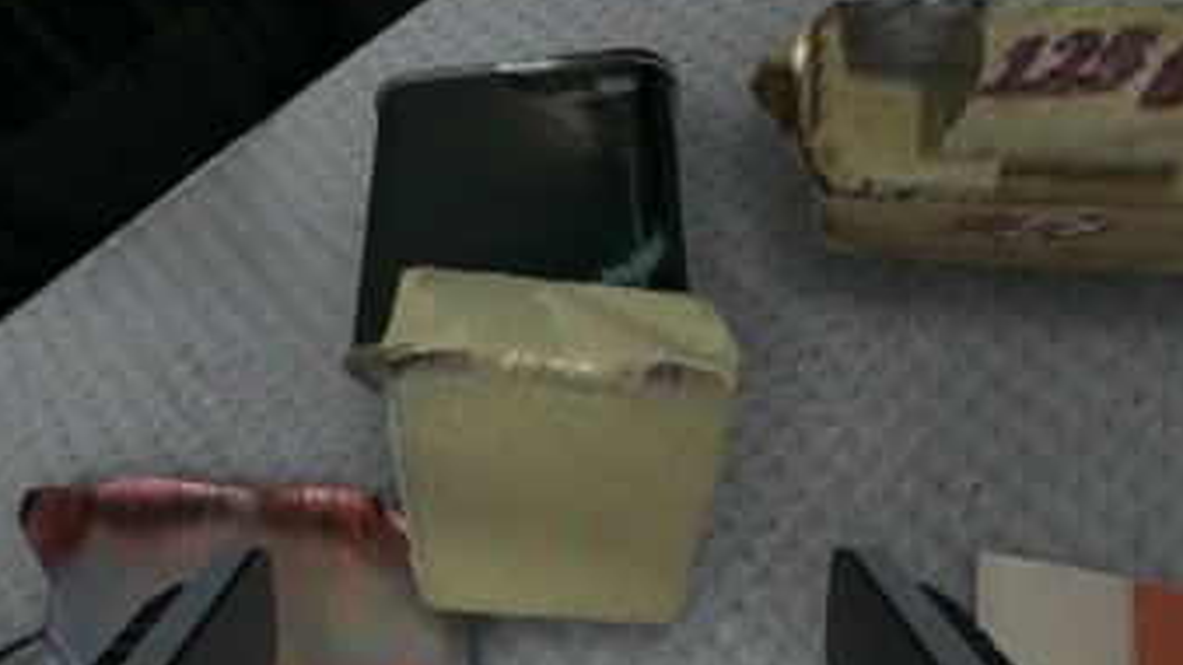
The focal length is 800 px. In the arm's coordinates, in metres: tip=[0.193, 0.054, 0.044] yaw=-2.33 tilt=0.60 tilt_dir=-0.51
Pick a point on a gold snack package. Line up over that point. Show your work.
Gold snack package: at (901, 120)
Spot straight below the gripper: (597, 596)
Offset right in the image ≈ 0.084 m
Offset up in the image ≈ 0.116 m
Image right, in the arm's axes = (cos(yaw), sin(yaw)) = (cos(-2.33), sin(-2.33)) = (-0.688, -0.725)
Image up, in the arm's axes = (-sin(yaw), cos(yaw)) = (0.725, -0.688)
Move = offset right × image right + offset up × image up = 0.084 × (-0.688, -0.725) + 0.116 × (0.725, -0.688) = (0.026, -0.141) m
Goal = tip + move = (0.193, 0.054) + (0.026, -0.141) = (0.219, -0.087) m
Distance to move = √(0.026² + (-0.141)²) = 0.143 m
Lined up already (within 0.02 m)? 0.143 ≥ 0.02, so no
